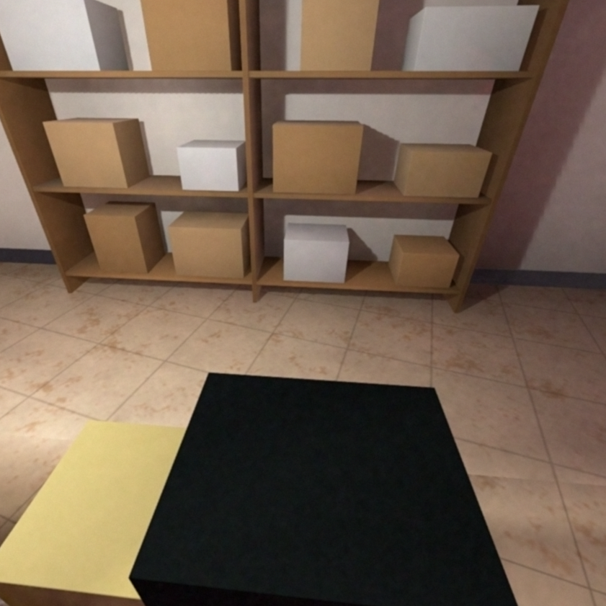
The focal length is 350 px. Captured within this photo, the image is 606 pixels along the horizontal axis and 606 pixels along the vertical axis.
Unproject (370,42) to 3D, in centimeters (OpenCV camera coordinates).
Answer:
(26.1, -104.4, 155.9)

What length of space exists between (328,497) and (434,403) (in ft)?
0.899

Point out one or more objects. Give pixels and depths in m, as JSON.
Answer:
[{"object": "large black box", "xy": [347, 508], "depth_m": 0.451}]

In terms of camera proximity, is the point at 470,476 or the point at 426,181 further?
the point at 426,181

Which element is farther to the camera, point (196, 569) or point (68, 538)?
point (68, 538)

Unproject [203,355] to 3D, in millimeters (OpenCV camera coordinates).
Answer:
(-504, 275, 1670)

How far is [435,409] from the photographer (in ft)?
2.032

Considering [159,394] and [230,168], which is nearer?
[159,394]

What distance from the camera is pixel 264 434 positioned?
548 mm

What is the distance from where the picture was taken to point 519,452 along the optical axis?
1.287 metres

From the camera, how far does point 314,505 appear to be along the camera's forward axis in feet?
1.480

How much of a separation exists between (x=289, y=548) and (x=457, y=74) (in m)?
1.817

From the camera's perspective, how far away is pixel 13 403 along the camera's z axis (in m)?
1.331

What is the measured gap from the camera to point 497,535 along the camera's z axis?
1019 millimetres

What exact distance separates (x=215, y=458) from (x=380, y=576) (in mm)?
266

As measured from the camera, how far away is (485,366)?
1.711 m

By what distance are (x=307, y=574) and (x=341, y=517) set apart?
3.30 inches

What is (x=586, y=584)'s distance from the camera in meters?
0.923
